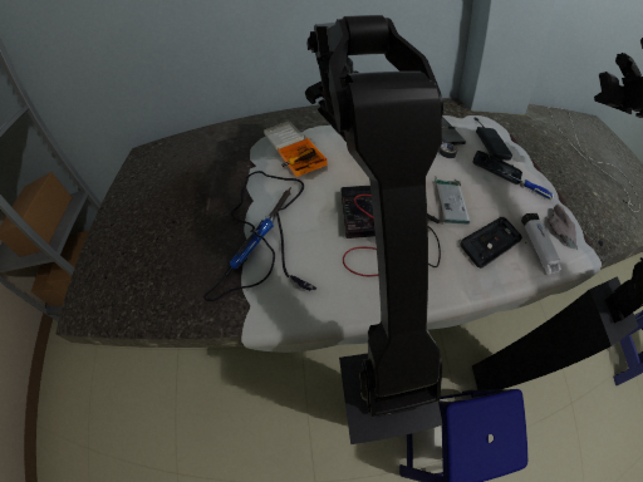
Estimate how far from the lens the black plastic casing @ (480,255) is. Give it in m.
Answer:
About 0.487 m.
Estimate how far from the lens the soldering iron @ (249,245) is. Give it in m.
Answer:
About 0.527 m.
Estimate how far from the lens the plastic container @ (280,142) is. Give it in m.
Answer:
About 0.755 m.
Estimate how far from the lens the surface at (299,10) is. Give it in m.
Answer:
About 0.610 m.
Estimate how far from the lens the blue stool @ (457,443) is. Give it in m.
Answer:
About 0.513 m.
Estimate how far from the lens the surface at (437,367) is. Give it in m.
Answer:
About 0.253 m.
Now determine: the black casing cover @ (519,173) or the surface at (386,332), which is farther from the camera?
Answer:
The black casing cover @ (519,173).
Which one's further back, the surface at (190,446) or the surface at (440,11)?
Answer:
The surface at (190,446).
